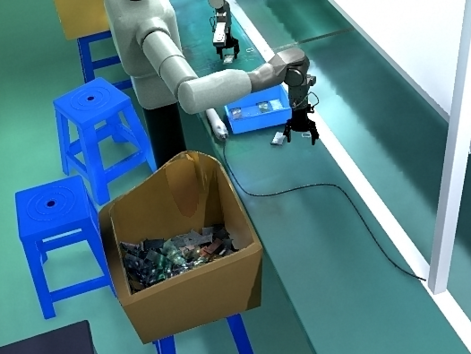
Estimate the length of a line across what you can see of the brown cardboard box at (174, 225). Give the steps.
True size ≈ 53.9 cm
Edges: (156, 171), (206, 323)
Size in the image = sqrt((206 - 156)^2 + (323 - 171)^2) = 160 px
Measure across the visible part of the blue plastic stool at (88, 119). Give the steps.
True size ≈ 46.8 cm
Edges: (73, 89), (117, 177)
Size in the image = sqrt((117 - 73)^2 + (177 - 89)^2) = 98 px
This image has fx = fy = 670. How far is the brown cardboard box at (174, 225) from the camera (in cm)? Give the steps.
Distance = focal length * true size / size in the image = 670 * 53.9 / 160 = 225.7 cm
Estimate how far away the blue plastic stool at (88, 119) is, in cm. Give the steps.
Distance = focal length * true size / size in the image = 670 * 46.8 / 98 = 320.0 cm
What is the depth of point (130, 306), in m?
1.909
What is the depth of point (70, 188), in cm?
267.7
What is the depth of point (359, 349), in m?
1.647
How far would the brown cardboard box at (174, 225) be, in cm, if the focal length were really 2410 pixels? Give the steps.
Distance = focal length * true size / size in the image = 2410 * 53.9 / 160 = 811.9 cm
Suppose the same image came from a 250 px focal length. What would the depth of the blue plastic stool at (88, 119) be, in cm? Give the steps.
Distance = focal length * true size / size in the image = 250 * 46.8 / 98 = 119.4 cm
